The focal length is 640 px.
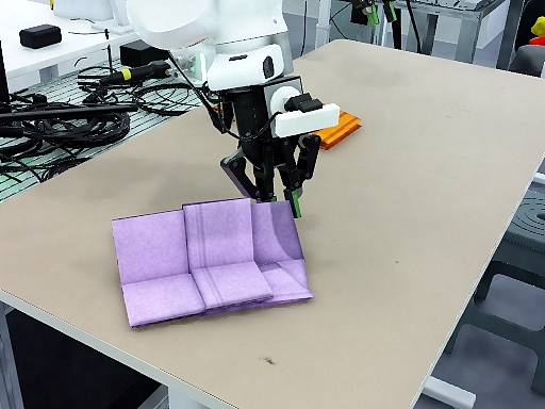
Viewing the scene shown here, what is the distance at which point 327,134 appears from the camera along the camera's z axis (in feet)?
3.561

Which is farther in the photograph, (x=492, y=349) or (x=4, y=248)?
(x=492, y=349)

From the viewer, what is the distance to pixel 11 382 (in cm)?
103.3

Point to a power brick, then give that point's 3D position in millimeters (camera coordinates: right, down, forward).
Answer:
[53, 37], at (-573, -436, 1677)

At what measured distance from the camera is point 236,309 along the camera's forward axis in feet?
2.277

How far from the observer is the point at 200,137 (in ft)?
3.573

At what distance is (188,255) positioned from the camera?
723mm

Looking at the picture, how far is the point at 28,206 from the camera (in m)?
0.867

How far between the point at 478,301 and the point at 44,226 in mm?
1740

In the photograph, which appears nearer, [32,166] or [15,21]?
[32,166]

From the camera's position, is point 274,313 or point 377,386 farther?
point 274,313

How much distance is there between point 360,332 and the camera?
2.217ft

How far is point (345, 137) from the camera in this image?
1119mm

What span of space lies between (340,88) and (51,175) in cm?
60.2

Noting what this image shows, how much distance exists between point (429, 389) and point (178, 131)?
1116 millimetres

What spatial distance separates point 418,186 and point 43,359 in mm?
1045

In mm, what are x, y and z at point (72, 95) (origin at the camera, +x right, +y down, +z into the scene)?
(-492, -269, 1579)

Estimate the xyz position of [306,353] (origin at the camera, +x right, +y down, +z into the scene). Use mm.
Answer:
(34, 149, 645)
